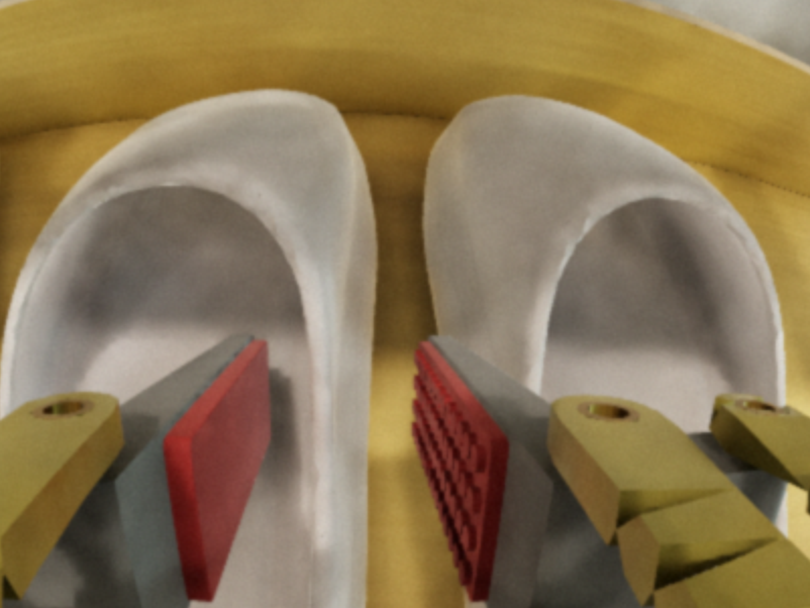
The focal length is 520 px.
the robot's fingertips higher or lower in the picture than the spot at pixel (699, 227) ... Lower.
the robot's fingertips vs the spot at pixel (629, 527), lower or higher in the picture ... Higher.
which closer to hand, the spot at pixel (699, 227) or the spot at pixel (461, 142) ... The spot at pixel (461, 142).
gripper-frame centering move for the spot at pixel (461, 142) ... Right by 3.8cm; up by 6.4cm.
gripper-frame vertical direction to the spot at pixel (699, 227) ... Up.
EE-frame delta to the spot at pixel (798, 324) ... Right by 20.3cm; up by 0.8cm; forward by 6.9cm.
